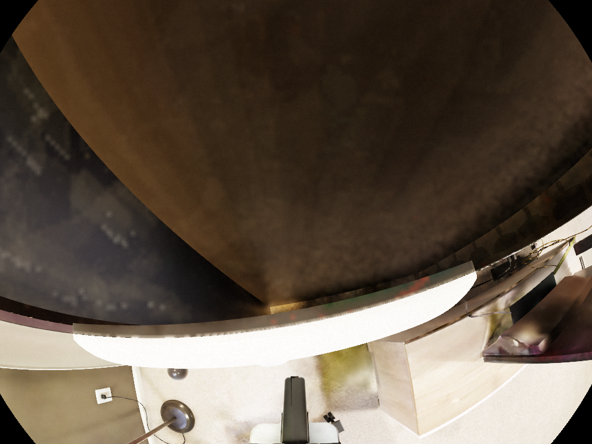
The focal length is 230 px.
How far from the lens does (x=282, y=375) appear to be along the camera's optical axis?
100.9 centimetres

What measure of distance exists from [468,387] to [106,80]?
1164 mm

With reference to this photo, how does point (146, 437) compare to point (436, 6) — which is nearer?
point (436, 6)

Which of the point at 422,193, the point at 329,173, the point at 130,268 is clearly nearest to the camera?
the point at 130,268

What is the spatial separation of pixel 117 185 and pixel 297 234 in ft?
0.728

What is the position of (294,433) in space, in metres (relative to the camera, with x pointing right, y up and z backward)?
(0.000, -0.081, -0.064)

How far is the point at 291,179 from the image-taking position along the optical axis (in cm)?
19.4

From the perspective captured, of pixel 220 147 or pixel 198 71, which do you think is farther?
pixel 220 147

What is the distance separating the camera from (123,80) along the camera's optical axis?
3.14 inches

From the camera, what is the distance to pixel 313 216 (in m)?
0.268

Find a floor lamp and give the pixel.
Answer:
(177, 413)

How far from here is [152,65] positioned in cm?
8.0

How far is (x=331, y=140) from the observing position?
159 millimetres

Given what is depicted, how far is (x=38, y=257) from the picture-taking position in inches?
2.37

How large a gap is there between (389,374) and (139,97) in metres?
1.134

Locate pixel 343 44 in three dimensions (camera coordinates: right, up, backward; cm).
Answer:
(2.4, 8.9, -9.2)

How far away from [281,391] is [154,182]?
1.210m

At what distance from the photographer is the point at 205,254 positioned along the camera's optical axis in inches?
12.40
